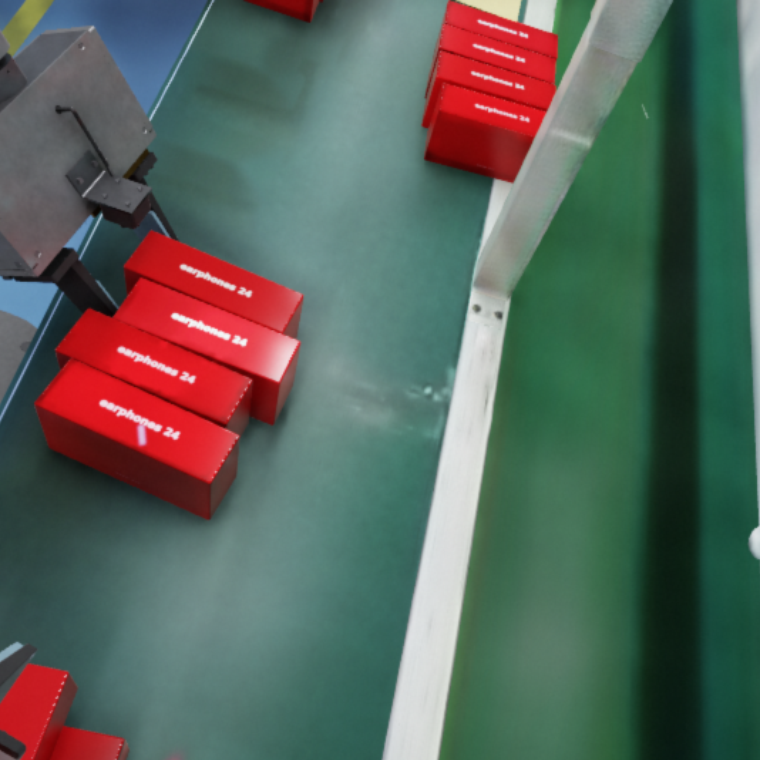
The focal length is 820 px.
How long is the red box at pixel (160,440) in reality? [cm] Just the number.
13.3
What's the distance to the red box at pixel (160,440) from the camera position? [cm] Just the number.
52.9
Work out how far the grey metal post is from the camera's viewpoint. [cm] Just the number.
53.9
